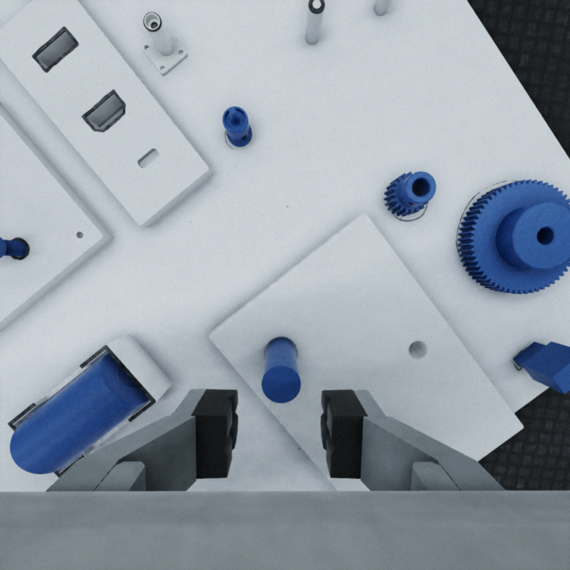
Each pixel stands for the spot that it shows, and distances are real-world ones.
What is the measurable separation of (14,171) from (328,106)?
0.17 m

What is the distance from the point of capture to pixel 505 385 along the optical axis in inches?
6.02

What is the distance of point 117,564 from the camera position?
26 mm

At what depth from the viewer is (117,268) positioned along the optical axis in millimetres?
143

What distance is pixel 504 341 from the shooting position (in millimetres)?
150

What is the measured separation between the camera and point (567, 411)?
0.535ft

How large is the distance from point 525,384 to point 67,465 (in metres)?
0.26

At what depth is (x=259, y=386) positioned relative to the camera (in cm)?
13.6

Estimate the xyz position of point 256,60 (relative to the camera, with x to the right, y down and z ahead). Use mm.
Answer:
(-15, -119, 135)

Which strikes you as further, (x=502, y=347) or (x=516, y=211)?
(x=502, y=347)

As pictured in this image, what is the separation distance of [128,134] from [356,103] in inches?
4.72

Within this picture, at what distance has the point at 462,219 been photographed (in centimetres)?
14.4

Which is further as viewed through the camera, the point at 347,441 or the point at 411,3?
the point at 411,3

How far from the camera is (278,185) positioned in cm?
14.0

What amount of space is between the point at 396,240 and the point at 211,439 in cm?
13.1

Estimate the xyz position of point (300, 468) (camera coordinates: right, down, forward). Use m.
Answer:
(0.010, 0.112, 0.155)

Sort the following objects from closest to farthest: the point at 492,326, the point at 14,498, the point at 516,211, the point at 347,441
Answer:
the point at 14,498, the point at 347,441, the point at 516,211, the point at 492,326
